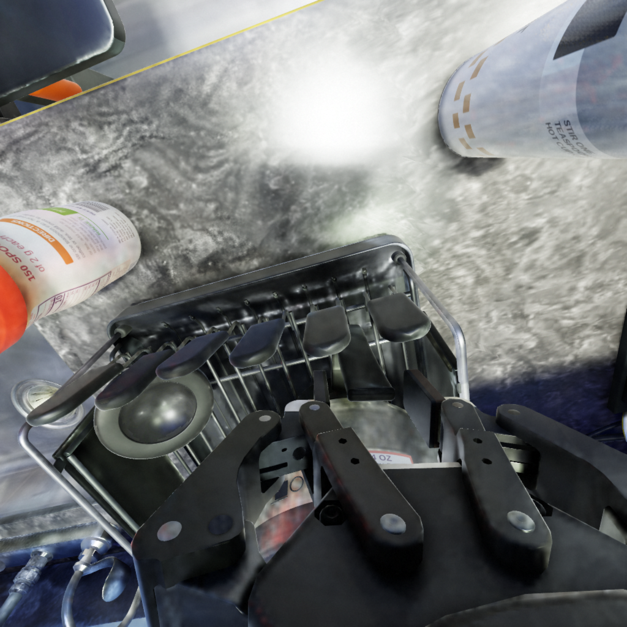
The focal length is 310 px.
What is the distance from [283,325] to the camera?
8.59 inches

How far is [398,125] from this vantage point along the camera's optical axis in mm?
260

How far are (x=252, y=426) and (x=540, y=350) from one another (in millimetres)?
395

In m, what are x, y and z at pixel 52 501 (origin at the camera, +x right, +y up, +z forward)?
(-0.447, -0.321, 0.525)

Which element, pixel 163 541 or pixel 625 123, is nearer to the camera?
pixel 163 541

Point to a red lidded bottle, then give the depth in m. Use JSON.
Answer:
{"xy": [67, 237], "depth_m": 0.214}

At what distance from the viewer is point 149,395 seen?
0.265 meters

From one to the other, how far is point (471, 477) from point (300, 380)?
0.964 feet

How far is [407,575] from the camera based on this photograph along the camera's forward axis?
0.060 m

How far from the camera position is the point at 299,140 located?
0.264 m

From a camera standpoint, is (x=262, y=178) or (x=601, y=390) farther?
(x=601, y=390)

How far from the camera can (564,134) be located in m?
0.144

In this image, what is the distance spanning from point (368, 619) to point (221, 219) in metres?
0.296

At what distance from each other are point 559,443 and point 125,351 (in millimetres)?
346

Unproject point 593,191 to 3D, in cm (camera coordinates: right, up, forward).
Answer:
(26.2, 11.4, 28.7)

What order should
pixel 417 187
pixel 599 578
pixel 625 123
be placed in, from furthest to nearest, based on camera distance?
pixel 417 187 > pixel 625 123 > pixel 599 578

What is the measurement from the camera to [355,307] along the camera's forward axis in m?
0.268

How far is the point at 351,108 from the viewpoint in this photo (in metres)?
0.254
